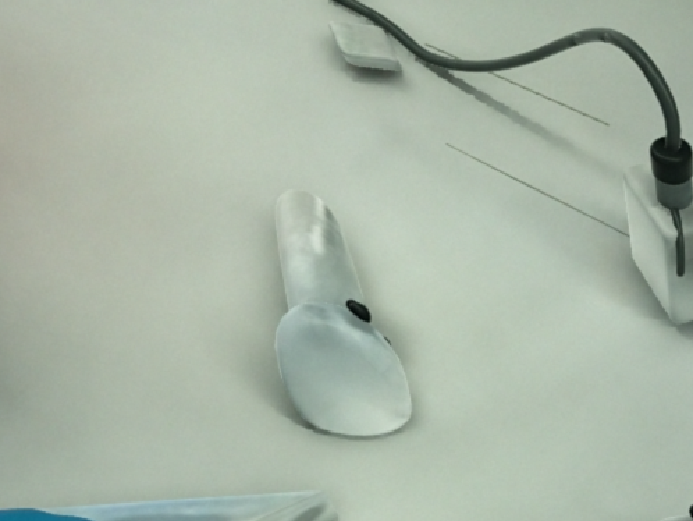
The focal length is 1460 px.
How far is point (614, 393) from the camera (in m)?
0.690
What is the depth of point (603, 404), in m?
0.686
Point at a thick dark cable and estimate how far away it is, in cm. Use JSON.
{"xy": [411, 46], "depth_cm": 86.0}
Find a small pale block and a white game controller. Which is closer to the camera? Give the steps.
Small pale block: at (377, 43), depth: about 84.1 cm
White game controller: at (317, 374), depth: about 67.3 cm
Comparison: 67.3 < 84.1
Answer: white game controller
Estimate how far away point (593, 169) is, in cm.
78.9
